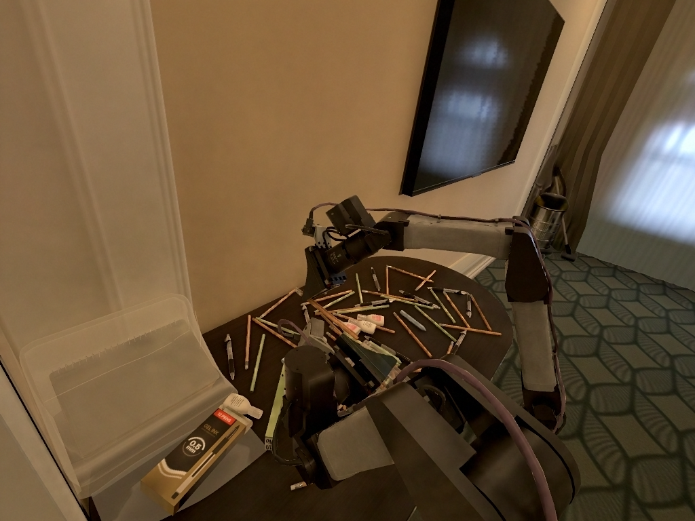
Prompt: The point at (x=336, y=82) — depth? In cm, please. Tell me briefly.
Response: 83.5 cm or so.

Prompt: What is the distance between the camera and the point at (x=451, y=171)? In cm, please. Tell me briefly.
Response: The camera is 147.3 cm from the point at (x=451, y=171).

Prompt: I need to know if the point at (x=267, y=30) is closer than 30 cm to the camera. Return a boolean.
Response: false

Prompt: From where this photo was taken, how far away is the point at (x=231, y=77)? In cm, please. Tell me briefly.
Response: Maybe 63.2 cm.

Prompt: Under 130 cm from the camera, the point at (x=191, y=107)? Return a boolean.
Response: true

